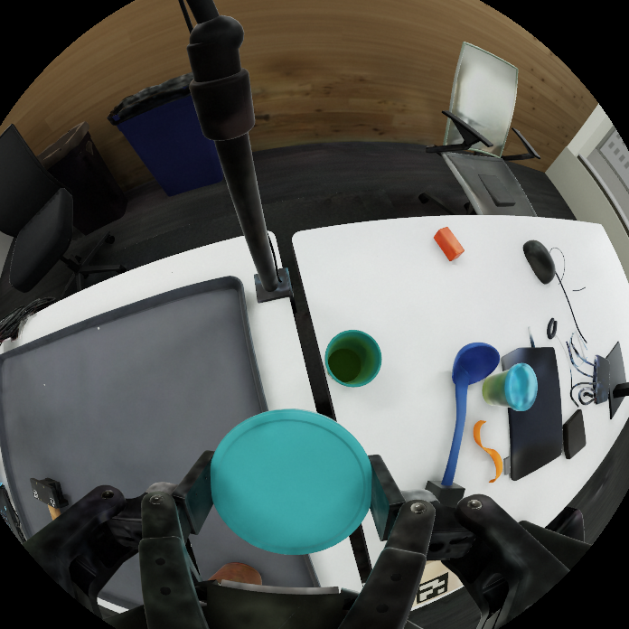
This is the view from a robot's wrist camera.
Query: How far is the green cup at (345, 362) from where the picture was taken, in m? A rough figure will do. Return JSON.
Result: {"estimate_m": 0.35}
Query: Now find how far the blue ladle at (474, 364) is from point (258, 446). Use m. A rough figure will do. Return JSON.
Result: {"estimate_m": 0.37}
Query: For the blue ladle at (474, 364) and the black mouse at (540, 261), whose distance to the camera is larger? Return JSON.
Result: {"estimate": "black mouse"}
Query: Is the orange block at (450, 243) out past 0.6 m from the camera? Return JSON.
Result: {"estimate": false}
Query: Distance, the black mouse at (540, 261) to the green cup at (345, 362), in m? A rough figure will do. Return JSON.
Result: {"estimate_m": 0.52}
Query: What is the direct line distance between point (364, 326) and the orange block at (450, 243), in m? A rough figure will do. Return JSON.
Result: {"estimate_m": 0.23}
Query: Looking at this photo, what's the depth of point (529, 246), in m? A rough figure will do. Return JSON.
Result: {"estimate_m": 0.43}
